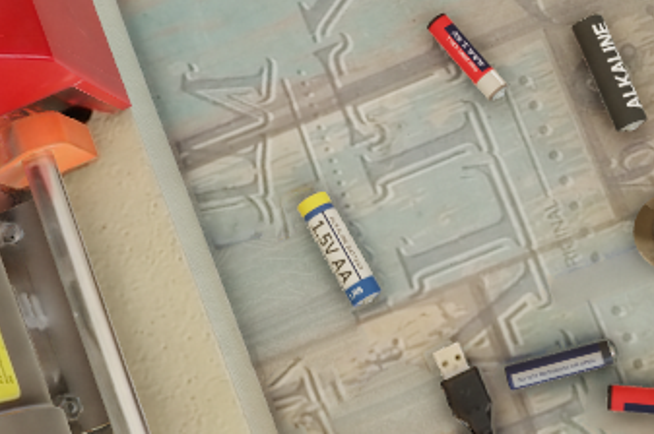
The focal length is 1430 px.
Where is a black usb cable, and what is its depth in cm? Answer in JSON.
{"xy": [468, 382], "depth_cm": 58.1}
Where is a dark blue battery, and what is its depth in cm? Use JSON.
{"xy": [524, 369], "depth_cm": 57.6}
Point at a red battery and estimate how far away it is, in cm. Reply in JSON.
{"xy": [488, 80], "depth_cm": 60.1}
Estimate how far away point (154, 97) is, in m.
0.64
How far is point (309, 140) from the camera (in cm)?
62.0
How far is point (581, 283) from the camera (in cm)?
58.9
